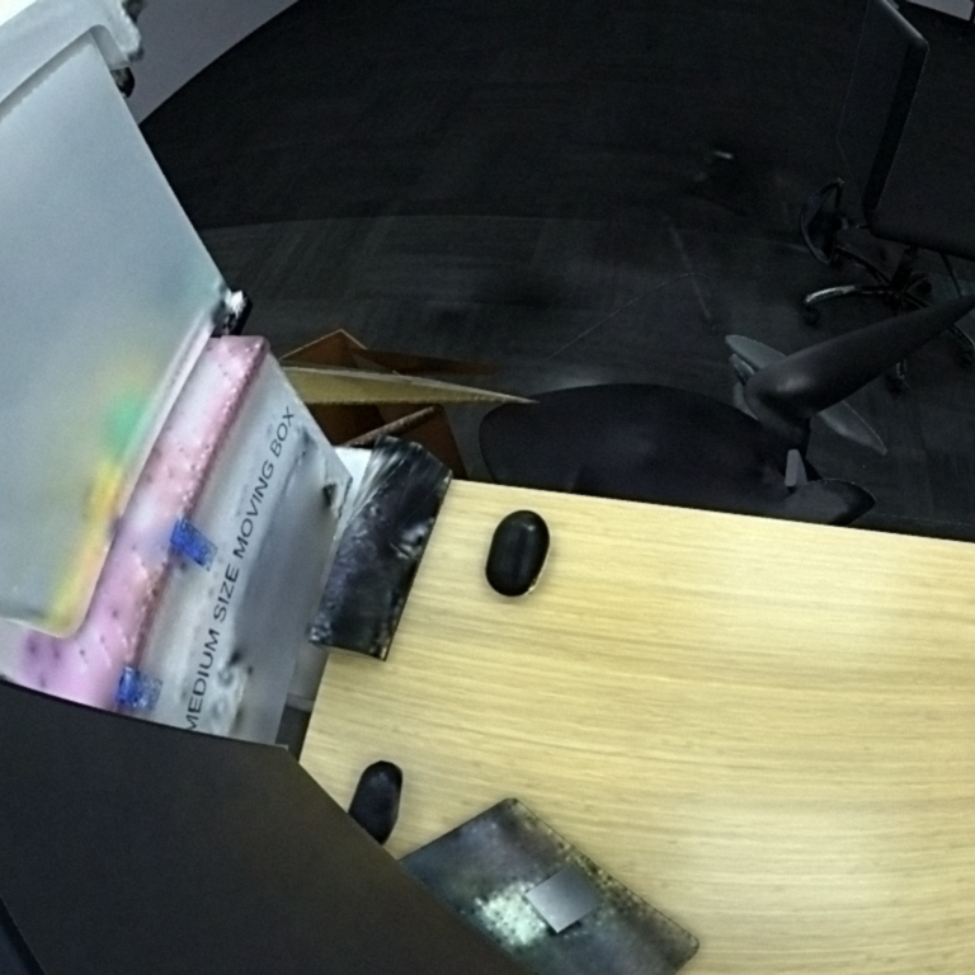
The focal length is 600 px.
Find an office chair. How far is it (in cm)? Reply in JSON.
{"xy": [937, 196], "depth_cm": 141.9}
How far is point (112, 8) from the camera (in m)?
0.278
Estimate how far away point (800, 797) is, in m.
0.489
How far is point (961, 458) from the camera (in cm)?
154.7
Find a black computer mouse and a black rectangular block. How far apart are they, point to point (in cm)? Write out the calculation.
Black computer mouse: at (514, 560), depth ≈ 59.2 cm
Black rectangular block: at (406, 499), depth ≈ 63.7 cm
Offset across the image ≈ 13.4 cm
Depth offset = 63.7 - 59.2 = 4.5 cm
Distance = √(offset across the image² + depth offset²) = √(13.4² + 4.5²) = 14.1 cm
